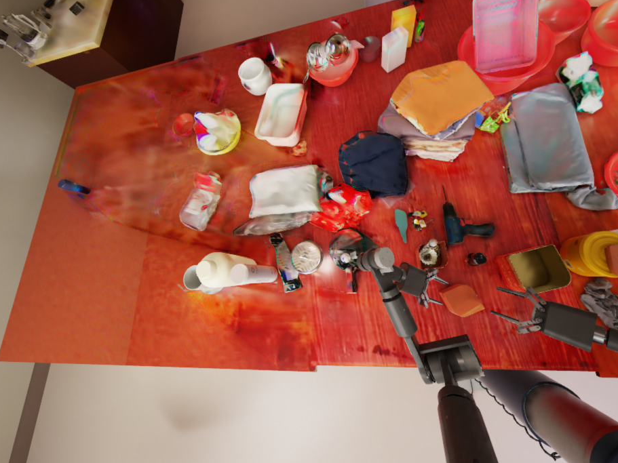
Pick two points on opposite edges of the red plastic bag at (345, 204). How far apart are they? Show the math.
Physical size ≈ 20.9 cm
Edge pixels: (329, 231), (355, 188)
Size in pixels = sqrt((355 - 329)^2 + (231 - 188)^2) = 50 px
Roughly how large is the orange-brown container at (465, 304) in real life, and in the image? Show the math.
Physical size ≈ 10.4 cm
Edge pixels: (447, 307), (474, 292)
Size in pixels = sqrt((474 - 447)^2 + (307 - 292)^2) = 31 px
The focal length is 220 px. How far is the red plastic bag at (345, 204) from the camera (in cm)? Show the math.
Distance from the camera = focal length * physical size / size in pixels = 220 * 20.9 / 50 = 92.0 cm
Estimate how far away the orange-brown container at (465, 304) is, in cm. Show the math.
Distance from the camera = focal length * physical size / size in pixels = 220 * 10.4 / 31 = 73.8 cm
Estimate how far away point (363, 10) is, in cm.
123.4
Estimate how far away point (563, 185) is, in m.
0.783
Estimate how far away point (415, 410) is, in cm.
138.0
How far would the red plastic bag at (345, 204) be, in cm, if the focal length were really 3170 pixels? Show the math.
Distance from the camera = focal length * physical size / size in pixels = 3170 * 20.9 / 50 = 1325.1 cm
